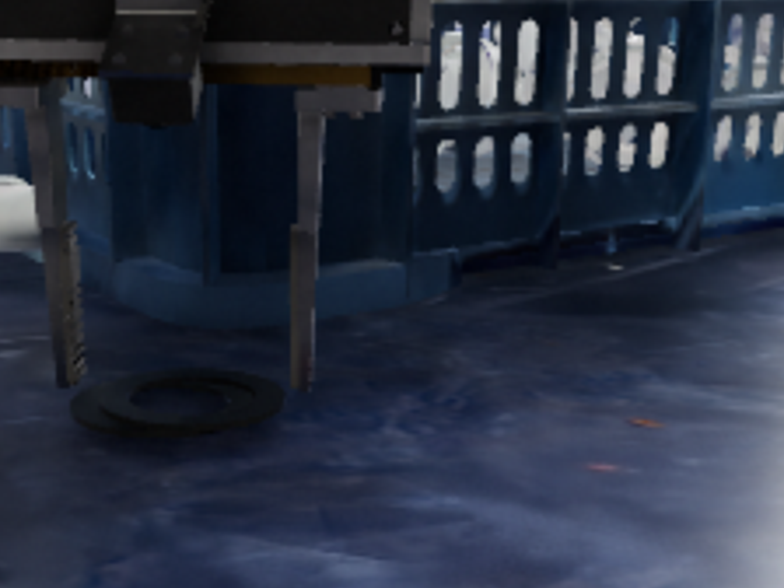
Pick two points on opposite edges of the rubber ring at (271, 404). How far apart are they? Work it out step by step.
True span ~ 6.4 cm
Opposite edges: (98, 399), (286, 399)
Span in pixels = 286 - 98 = 188 px
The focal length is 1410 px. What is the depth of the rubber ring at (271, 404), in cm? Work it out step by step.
Depth = focal length * true span / span in pixels = 1410 * 6.4 / 188 = 48.0 cm
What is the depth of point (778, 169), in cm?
76.8
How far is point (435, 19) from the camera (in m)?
0.616
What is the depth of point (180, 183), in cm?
60.1
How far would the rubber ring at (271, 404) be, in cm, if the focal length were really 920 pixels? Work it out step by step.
Depth = focal length * true span / span in pixels = 920 * 6.4 / 188 = 31.3 cm
